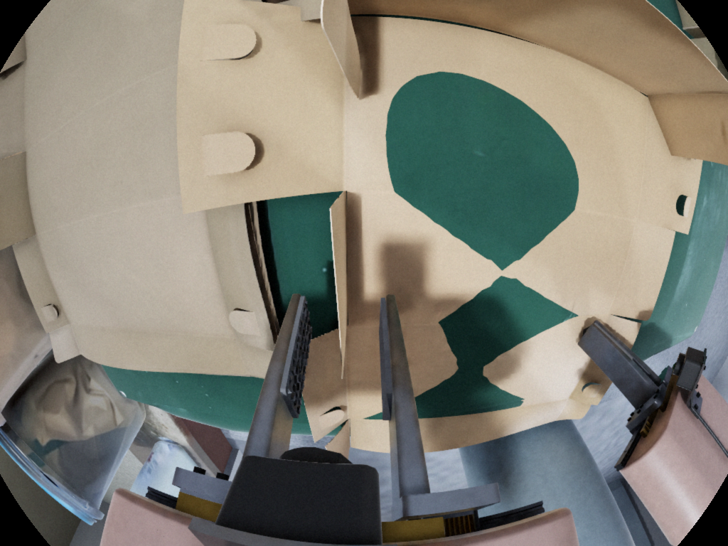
Which is nearer to the camera, would you say: the unfolded brown cardboard box @ 628,139 or point 452,468? Answer in a sentence.
Pretty sure it's the unfolded brown cardboard box @ 628,139.
Looking at this photo, is point 116,244 farther from the camera than point 537,358?
No
How far is the unfolded brown cardboard box @ 628,139 located from point 452,468? Tell me briefly.
~0.995 metres
